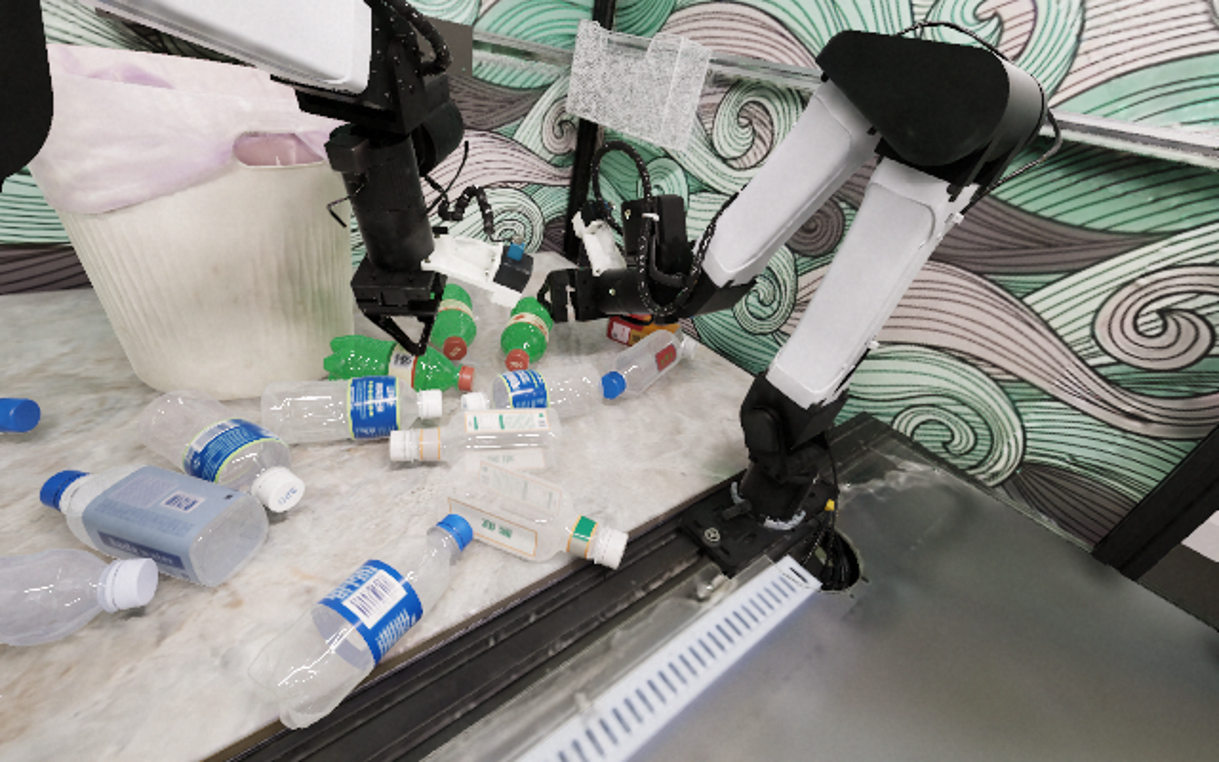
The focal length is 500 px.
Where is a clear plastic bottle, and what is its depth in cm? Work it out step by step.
Position in the image: (65, 593)
Opposite edges: (59, 548), (59, 638)
Span in the image = 638 − 548 = 90 px
Real span ≈ 5.4 cm
Distance = focal length × real span / span in the image = 500 × 5.4 / 90 = 30.0 cm
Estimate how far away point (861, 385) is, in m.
0.74
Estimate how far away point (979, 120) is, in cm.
28.5
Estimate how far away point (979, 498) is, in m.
0.61
